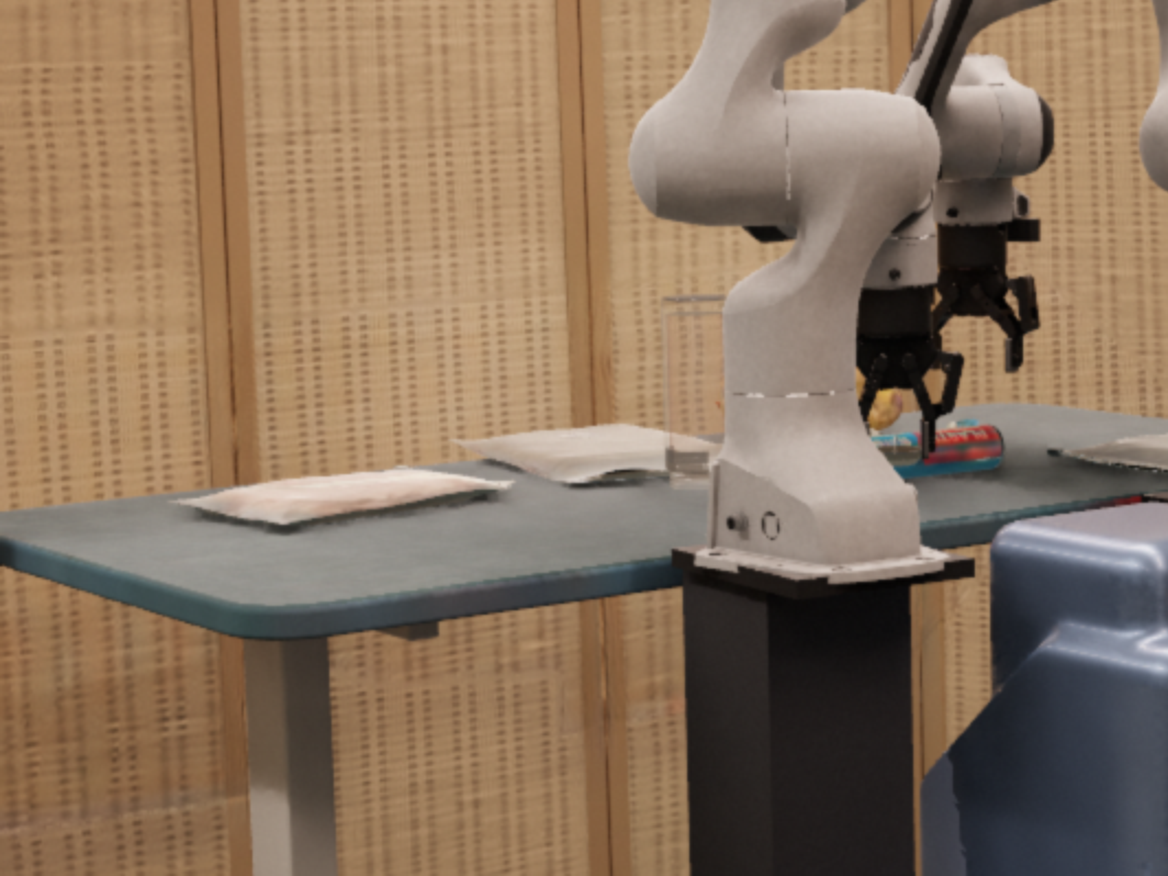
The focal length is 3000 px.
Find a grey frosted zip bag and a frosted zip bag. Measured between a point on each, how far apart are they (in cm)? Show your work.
Grey frosted zip bag: at (615, 451), depth ~ 314.9 cm
Frosted zip bag: at (385, 492), depth ~ 287.8 cm
Offset across the image ~ 21.7 cm
Depth offset = 314.9 - 287.8 = 27.1 cm
Distance = sqrt(offset across the image**2 + depth offset**2) = sqrt(21.7**2 + 27.1**2) = 34.7 cm
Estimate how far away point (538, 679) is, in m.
3.721
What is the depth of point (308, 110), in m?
3.483
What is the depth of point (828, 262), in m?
2.448
